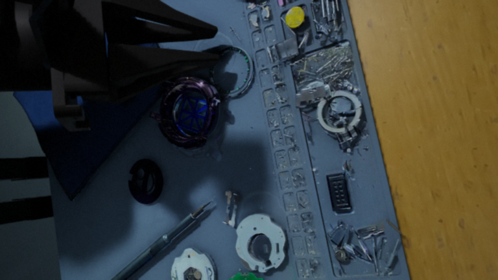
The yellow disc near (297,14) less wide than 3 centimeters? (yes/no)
yes
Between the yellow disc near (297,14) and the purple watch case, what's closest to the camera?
yellow disc
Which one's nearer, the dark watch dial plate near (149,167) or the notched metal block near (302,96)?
notched metal block
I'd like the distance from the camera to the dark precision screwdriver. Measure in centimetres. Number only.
28.2
